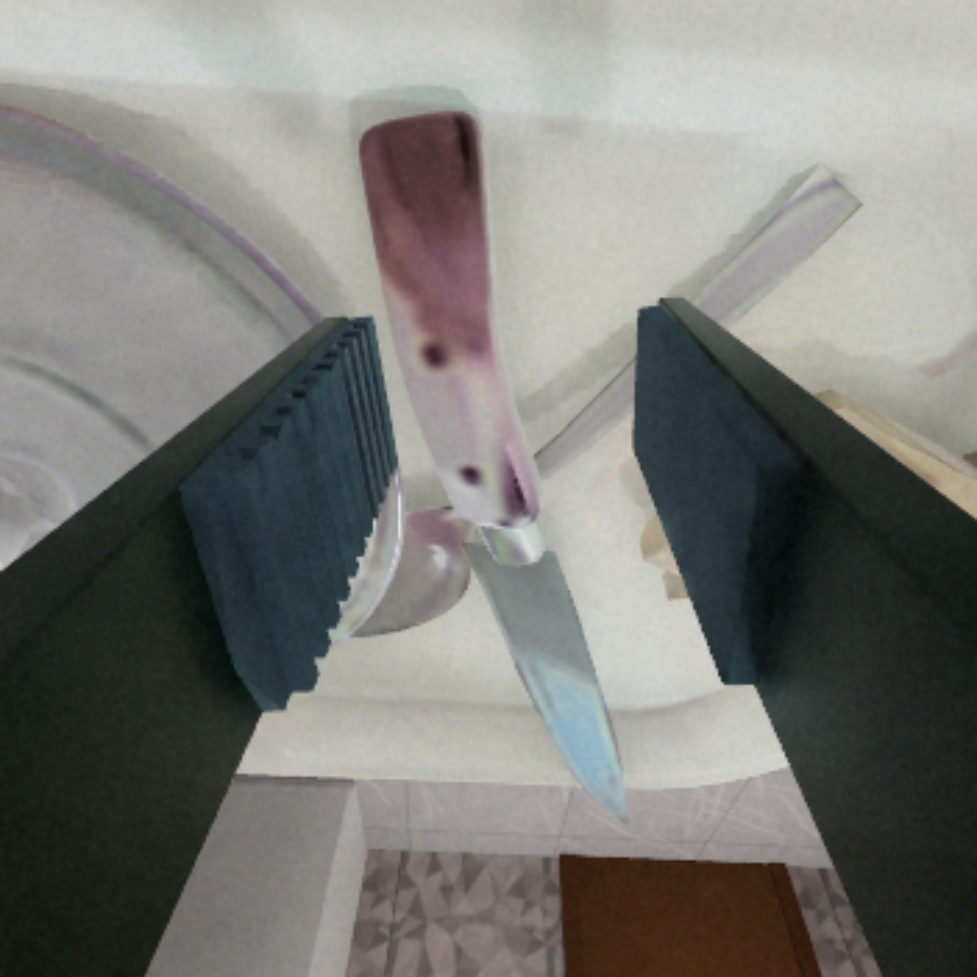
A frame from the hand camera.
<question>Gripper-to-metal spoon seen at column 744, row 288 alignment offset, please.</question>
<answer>0.048 metres to the right, 0.007 metres up</answer>
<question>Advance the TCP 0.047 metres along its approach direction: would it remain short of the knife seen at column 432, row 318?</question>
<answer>No</answer>
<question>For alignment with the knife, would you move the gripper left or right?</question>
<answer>Left</answer>
